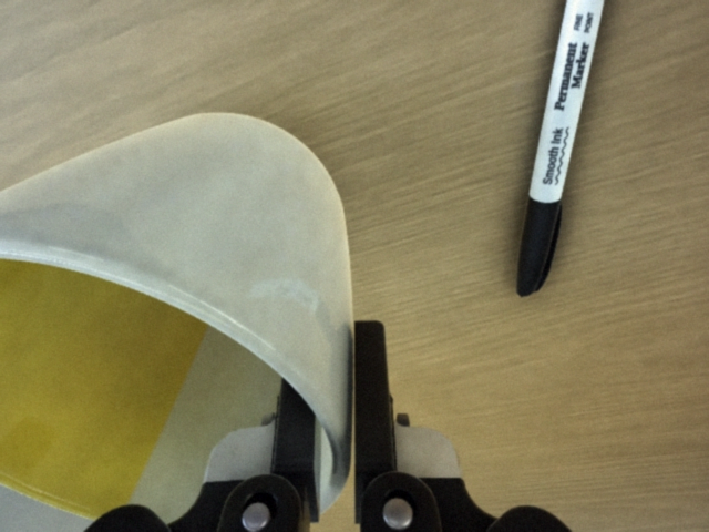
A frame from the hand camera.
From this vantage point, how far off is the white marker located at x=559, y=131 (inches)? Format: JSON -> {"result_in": 6.4}
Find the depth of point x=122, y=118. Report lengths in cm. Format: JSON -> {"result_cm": 18.9}
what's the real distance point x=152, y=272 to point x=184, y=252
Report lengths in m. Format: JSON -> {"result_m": 0.007}
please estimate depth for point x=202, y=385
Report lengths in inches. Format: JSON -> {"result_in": 6.0}
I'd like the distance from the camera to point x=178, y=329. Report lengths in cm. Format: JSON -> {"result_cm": 16.2}
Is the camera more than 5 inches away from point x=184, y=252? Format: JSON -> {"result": false}
